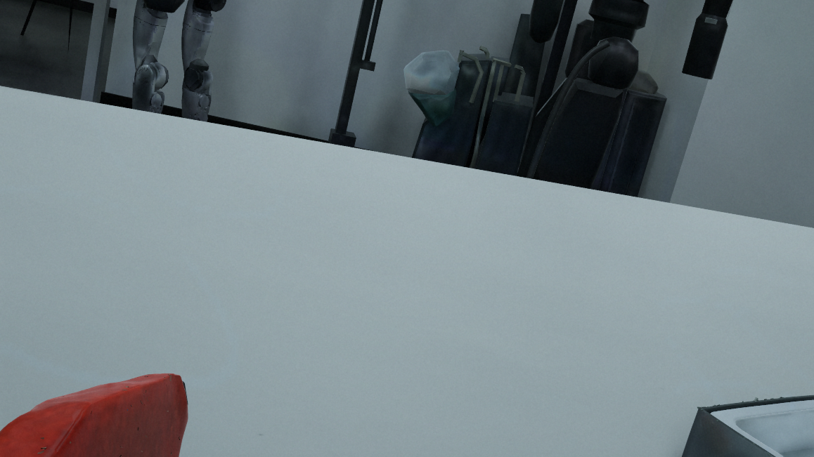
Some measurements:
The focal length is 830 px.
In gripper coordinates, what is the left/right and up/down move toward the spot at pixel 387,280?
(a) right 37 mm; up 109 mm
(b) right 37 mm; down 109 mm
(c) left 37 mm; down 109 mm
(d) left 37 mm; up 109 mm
c
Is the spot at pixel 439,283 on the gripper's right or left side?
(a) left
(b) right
a
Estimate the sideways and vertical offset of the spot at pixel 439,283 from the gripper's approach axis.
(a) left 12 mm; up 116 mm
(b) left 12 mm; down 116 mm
b
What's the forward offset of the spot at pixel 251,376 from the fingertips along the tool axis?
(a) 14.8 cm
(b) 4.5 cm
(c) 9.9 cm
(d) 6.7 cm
a
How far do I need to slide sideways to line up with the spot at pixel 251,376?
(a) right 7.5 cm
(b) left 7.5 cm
b
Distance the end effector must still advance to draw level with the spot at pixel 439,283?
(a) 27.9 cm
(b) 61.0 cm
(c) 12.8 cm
a
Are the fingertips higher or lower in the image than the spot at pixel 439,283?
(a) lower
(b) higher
a
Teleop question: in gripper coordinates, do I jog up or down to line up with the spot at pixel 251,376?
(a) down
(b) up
a
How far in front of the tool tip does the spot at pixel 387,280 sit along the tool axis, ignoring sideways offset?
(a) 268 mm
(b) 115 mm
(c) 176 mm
a
